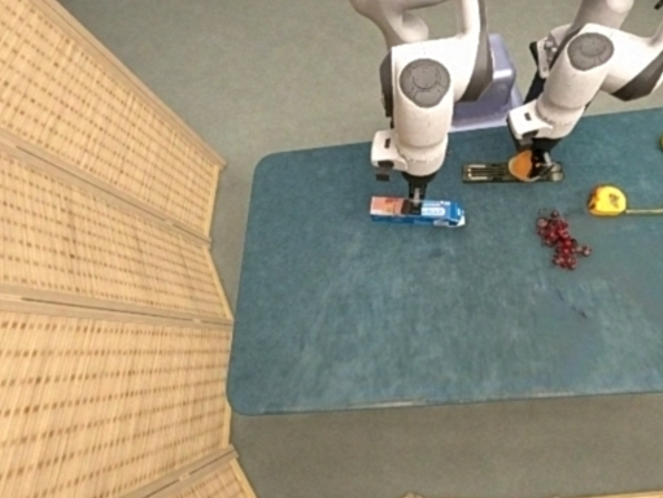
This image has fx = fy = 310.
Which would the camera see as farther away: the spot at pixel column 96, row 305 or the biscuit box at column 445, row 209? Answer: the spot at pixel column 96, row 305
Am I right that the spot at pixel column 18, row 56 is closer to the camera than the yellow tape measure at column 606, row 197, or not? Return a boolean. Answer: false
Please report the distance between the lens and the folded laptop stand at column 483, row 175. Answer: ~29.1 inches
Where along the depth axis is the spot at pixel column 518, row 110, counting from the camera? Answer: ~21.4 inches
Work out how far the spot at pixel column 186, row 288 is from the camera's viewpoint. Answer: ~57.1 inches
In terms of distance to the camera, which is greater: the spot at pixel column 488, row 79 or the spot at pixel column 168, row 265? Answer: the spot at pixel column 168, row 265
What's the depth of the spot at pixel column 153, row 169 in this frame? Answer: ~59.8 inches
